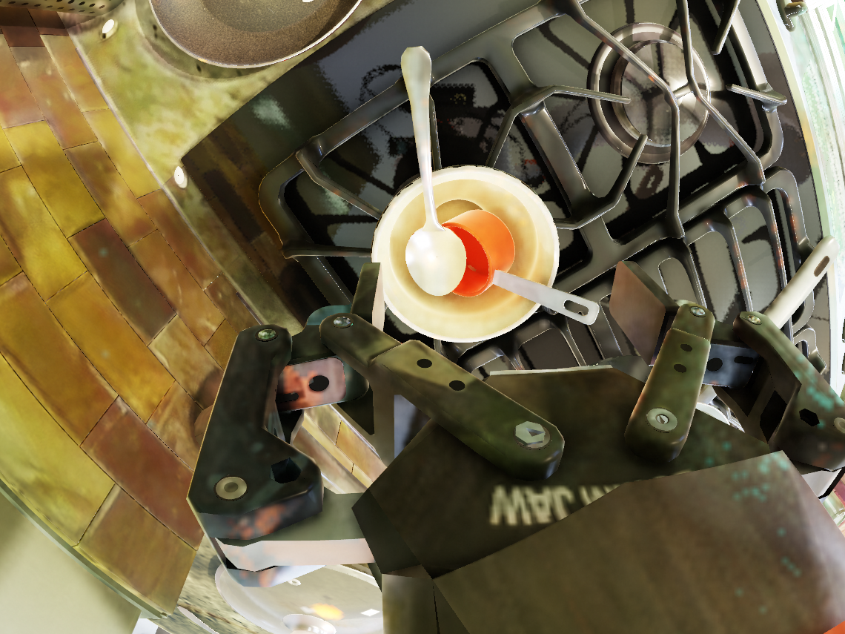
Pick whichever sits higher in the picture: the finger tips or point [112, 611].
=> In the picture, the finger tips appear higher than point [112, 611].
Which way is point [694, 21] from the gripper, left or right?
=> Aligning the TCP with point [694, 21] requires a shift to the right.
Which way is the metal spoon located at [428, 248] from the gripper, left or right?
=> Aligning the TCP with the metal spoon located at [428, 248] requires a shift to the left.
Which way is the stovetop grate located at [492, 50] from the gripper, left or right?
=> Aligning the TCP with the stovetop grate located at [492, 50] requires a shift to the right.
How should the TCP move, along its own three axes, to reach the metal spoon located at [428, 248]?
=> In the tool frame, the offset from the fingertips to the metal spoon located at [428, 248] is 2.2 centimetres to the left, 3.9 centimetres down and 12.2 centimetres forward.
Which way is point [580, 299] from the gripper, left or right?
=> Aligning the TCP with point [580, 299] requires a shift to the right.
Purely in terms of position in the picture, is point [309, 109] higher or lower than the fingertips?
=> In the picture, point [309, 109] appears higher than the fingertips.
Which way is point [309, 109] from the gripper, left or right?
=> Aligning the TCP with point [309, 109] requires a shift to the left.
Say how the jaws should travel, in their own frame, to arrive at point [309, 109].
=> Using the gripper's own axes, the move from the fingertips to point [309, 109] is 11.7 centimetres to the left, 4.6 centimetres up and 22.2 centimetres forward.
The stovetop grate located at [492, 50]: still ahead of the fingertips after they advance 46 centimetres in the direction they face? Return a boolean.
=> False
